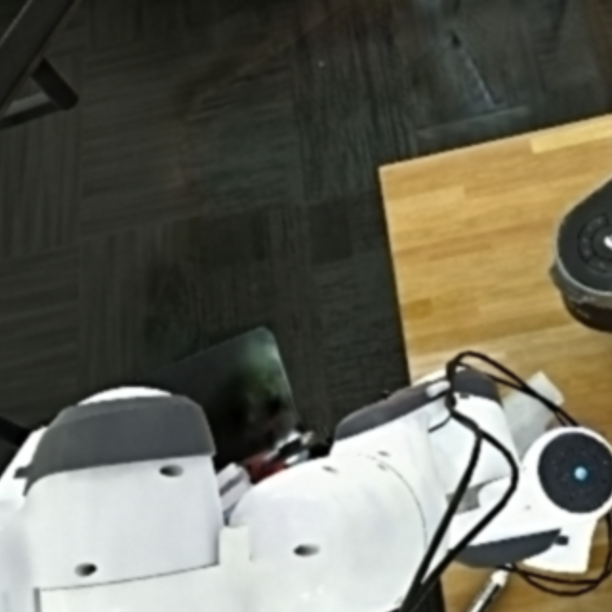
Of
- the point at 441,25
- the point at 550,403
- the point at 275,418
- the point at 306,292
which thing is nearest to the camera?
the point at 550,403

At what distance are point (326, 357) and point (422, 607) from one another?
568 mm

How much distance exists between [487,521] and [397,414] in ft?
0.489

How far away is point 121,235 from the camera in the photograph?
7.971 ft

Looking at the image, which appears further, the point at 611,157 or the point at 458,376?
the point at 611,157

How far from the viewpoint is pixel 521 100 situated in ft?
7.342

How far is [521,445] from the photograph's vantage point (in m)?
0.985

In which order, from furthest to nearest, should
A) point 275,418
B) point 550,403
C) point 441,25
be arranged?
point 441,25 > point 275,418 > point 550,403

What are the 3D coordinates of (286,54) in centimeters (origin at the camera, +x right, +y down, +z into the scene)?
(-5.1, -67.0, 249.4)

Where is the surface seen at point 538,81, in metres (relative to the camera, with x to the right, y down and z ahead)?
(0.566, -0.548, 2.243)

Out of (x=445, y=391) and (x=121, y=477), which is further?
(x=445, y=391)

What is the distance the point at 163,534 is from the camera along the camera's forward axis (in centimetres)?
55.0

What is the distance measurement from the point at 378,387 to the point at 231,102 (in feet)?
2.941

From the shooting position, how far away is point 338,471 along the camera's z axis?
60.8cm

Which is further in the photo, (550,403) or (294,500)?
(550,403)

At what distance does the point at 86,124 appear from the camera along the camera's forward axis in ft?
8.526

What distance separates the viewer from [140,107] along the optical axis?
2568 millimetres

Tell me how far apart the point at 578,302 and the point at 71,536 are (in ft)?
1.925

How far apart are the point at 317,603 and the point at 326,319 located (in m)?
1.623

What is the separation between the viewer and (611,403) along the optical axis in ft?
3.918

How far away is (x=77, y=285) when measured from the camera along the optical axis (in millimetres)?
2412

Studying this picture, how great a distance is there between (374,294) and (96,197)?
32.11 inches

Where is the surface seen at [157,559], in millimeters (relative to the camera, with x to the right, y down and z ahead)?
(-81, 140, 545)
